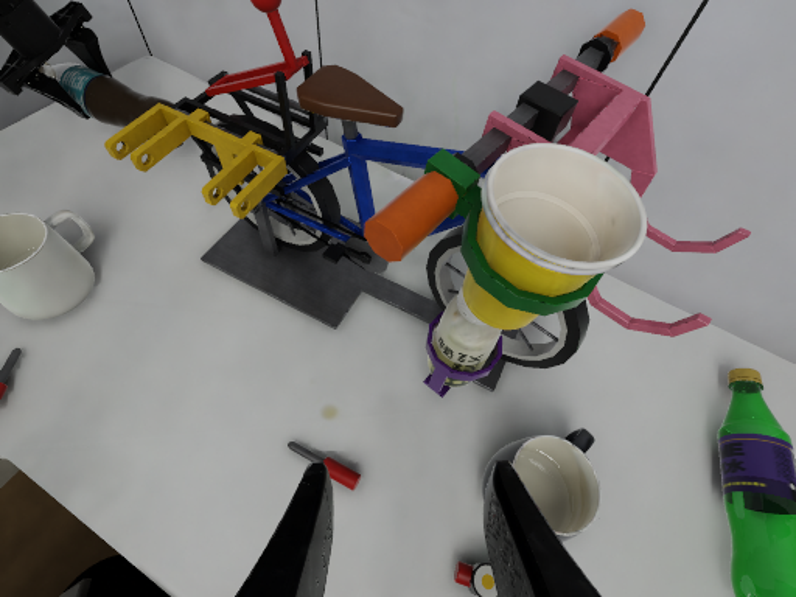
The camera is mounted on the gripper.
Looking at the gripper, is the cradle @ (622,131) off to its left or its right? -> Right.
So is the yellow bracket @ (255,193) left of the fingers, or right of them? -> Left.
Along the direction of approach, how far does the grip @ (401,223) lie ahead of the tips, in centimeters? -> 11.4 centimeters.
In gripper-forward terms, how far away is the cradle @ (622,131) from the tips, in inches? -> 9.4 inches.
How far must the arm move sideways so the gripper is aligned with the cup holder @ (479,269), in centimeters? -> Right 3.7 centimeters.
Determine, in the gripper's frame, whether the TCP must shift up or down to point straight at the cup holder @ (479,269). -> Up.
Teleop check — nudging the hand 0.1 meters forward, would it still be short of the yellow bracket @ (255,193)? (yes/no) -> Yes.
